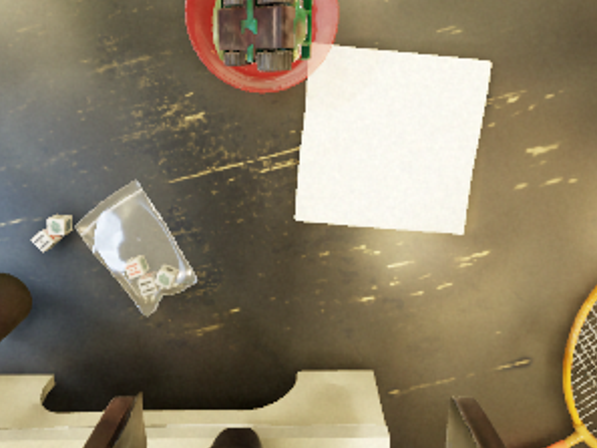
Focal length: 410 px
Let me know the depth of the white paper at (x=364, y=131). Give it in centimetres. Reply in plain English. The white paper at (x=364, y=131) appears at a camera distance of 37.3 cm.
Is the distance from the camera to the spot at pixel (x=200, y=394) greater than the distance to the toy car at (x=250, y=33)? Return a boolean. true
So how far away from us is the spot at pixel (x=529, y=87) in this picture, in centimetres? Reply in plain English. From the lens, the spot at pixel (x=529, y=87) is about 36.3 cm away.
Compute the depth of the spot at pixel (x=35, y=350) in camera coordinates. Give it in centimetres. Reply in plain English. The spot at pixel (x=35, y=350) is at a depth of 44.1 cm.
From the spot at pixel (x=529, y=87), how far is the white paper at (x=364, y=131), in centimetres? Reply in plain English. The spot at pixel (x=529, y=87) and the white paper at (x=364, y=131) sit about 15.8 cm from each other.
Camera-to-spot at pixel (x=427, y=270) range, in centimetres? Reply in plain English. From the lens, the spot at pixel (x=427, y=270) is about 41.6 cm away.
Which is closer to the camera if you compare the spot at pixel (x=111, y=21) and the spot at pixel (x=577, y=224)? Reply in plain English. Between the spot at pixel (x=111, y=21) and the spot at pixel (x=577, y=224), the lens is nearest to the spot at pixel (x=111, y=21).
